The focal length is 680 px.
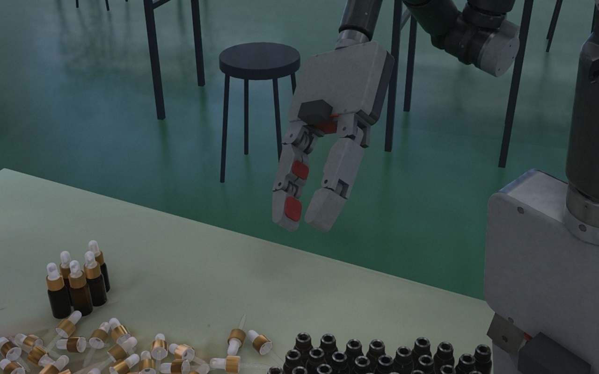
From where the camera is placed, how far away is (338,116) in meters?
0.917

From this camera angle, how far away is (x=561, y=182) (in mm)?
449

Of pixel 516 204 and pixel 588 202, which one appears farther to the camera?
pixel 516 204

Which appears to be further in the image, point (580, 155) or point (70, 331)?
point (70, 331)

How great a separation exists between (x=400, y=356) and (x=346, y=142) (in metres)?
0.290

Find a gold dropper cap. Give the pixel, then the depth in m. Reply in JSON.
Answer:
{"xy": [234, 363], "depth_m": 0.774}

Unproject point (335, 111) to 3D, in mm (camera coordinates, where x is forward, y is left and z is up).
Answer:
(923, -49, 103)

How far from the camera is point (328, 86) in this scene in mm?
956

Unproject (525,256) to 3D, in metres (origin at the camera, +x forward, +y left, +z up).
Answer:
(0.455, -0.152, -0.047)

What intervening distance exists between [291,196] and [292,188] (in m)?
0.021

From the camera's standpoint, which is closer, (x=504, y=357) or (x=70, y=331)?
(x=504, y=357)

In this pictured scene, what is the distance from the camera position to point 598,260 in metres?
0.403

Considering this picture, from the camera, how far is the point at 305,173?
3.144ft

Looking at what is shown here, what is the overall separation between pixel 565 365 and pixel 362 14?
25.61 inches

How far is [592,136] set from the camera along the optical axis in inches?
14.12

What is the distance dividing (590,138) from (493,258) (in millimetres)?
147

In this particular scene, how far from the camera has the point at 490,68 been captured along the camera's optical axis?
45.06 inches

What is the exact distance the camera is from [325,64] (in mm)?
983
